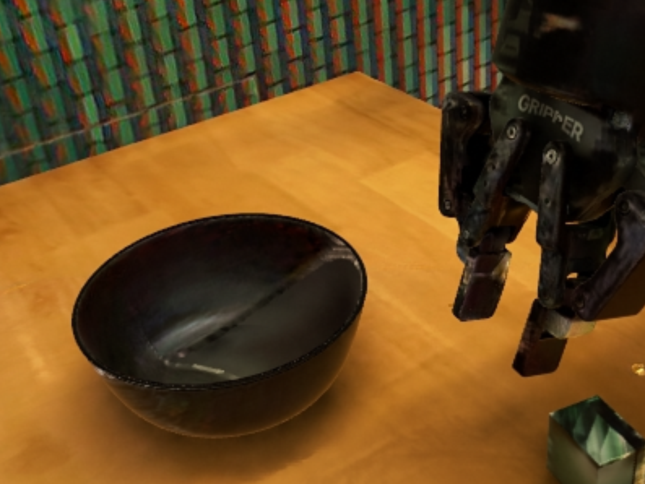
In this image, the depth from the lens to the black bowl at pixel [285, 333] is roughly 21.2 inches.
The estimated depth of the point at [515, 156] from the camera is 14.1 inches.
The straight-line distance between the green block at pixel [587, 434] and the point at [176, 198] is 16.7 inches.
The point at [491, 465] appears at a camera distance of 17.3 inches.
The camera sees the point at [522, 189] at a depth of 14.3 inches.
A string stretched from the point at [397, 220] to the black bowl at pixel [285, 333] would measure 6.4 inches.
